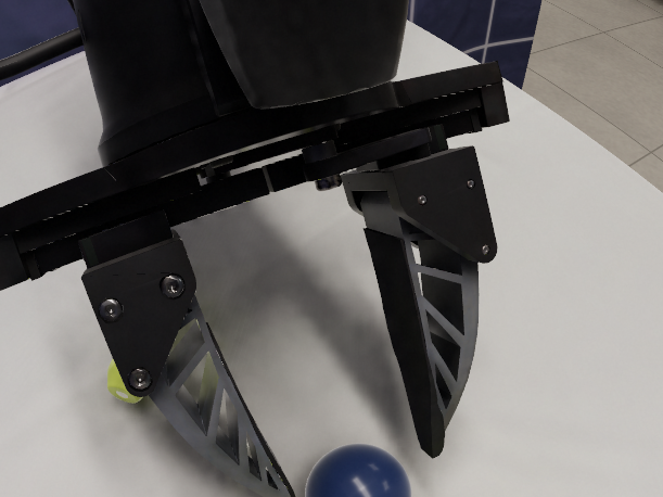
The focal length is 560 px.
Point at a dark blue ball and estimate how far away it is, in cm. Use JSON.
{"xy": [356, 489], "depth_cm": 16.0}
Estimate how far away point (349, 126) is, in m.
0.143
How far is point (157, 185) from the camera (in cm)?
13.0
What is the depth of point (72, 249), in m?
0.127
